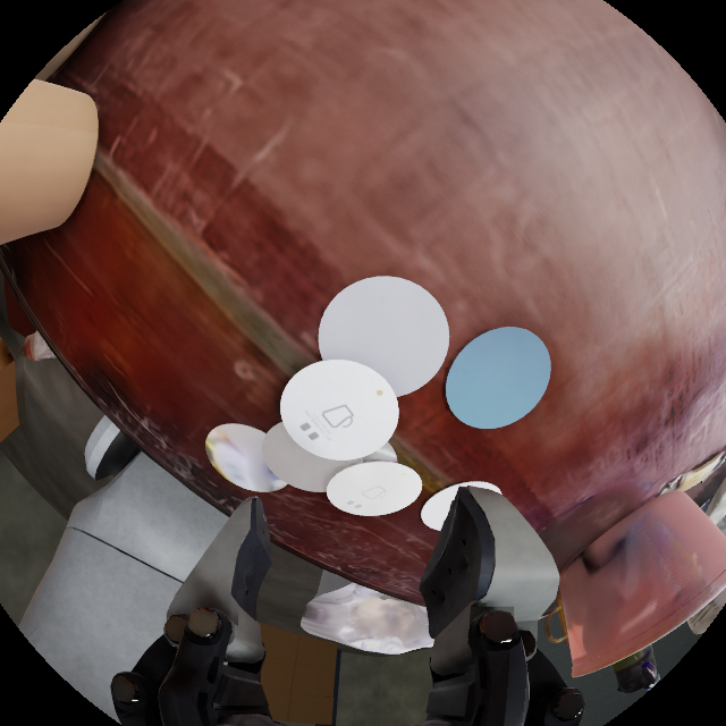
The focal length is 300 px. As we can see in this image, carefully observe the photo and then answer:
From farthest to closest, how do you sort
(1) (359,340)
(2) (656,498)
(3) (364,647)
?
(3) (364,647) → (2) (656,498) → (1) (359,340)

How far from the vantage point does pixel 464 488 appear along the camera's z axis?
0.07 m

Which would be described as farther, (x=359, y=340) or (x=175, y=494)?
(x=175, y=494)

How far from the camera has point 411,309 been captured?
0.11 m

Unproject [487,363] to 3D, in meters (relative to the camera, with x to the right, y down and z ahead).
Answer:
(0.053, 0.000, 0.120)

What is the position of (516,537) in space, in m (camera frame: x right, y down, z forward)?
(0.032, 0.036, 0.050)

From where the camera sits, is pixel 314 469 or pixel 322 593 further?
pixel 322 593

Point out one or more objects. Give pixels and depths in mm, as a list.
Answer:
- round white tag (313, 402): 127 mm
- light blue disc (504, 355): 118 mm

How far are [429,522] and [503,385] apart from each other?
4.13 inches

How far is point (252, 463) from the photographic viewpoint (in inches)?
5.96

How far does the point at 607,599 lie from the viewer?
0.14 metres

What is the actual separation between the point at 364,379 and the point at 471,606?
9.2cm

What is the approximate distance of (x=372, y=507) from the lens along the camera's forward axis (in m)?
0.16

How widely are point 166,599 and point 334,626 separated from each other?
0.53 m

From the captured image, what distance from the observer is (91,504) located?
0.587 ft

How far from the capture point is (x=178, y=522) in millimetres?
208

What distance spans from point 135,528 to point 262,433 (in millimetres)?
186

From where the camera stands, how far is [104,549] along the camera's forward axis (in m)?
0.15
